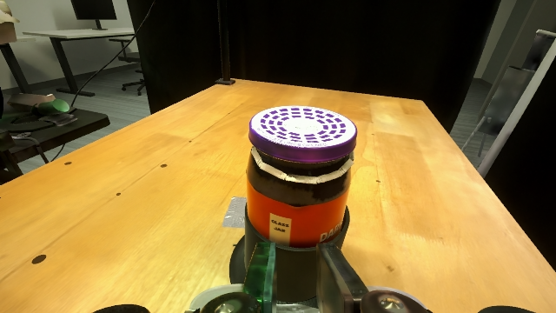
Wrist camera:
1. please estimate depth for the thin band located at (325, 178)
0.132 m from the camera.
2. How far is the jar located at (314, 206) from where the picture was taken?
About 0.137 m from the camera.
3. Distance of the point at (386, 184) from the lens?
That's 0.327 m.
